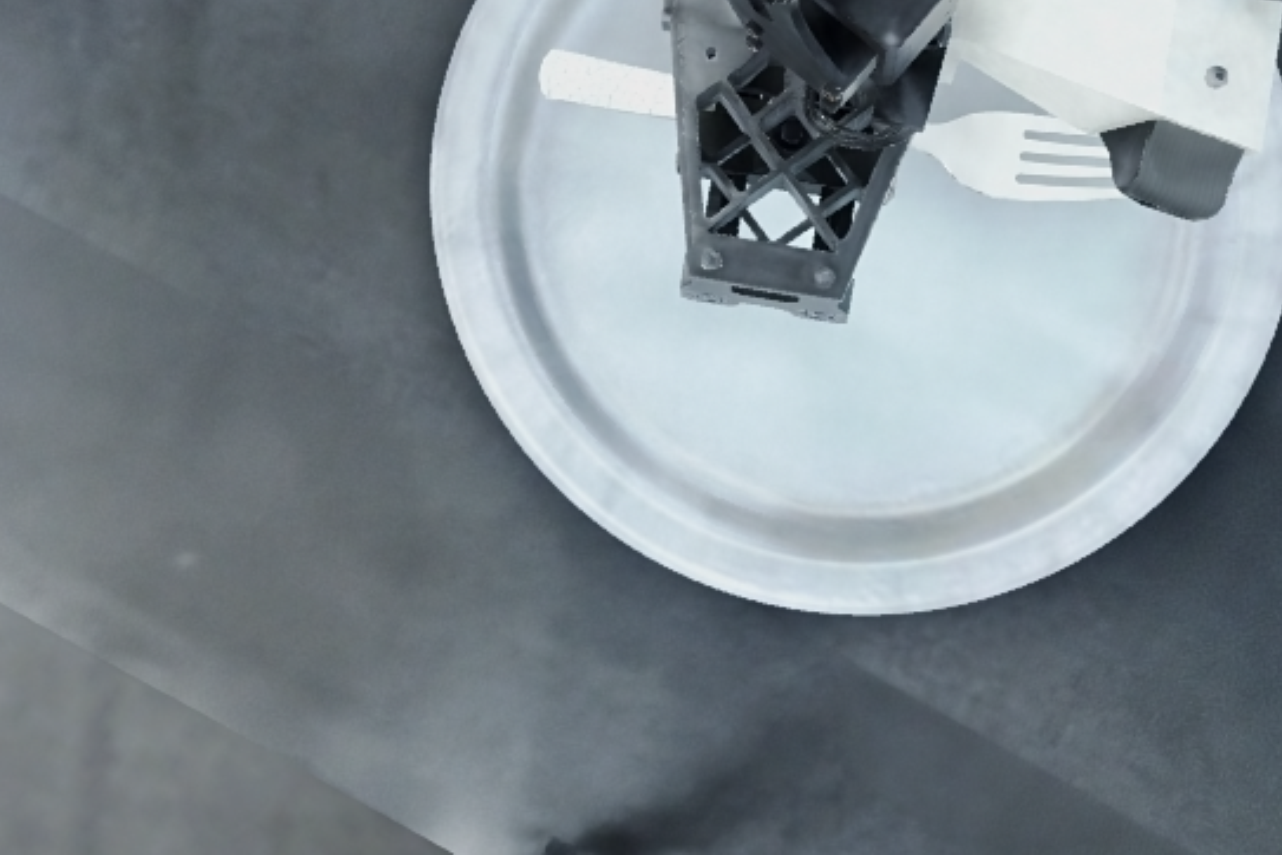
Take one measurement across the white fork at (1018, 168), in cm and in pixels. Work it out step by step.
Physical size ≈ 2.7 cm
Edges: (1018, 113), (1018, 200)
Apparent size = 200 − 113 = 87 px
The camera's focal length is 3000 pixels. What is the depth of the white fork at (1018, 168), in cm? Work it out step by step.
Distance = focal length × physical size / apparent size = 3000 × 2.7 / 87 = 93.1 cm
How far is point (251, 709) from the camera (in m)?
0.909
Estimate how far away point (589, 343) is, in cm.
92.6
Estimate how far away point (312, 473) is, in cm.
92.2
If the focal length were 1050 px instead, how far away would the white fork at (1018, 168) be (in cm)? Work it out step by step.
Distance = focal length × physical size / apparent size = 1050 × 2.7 / 87 = 32.6 cm
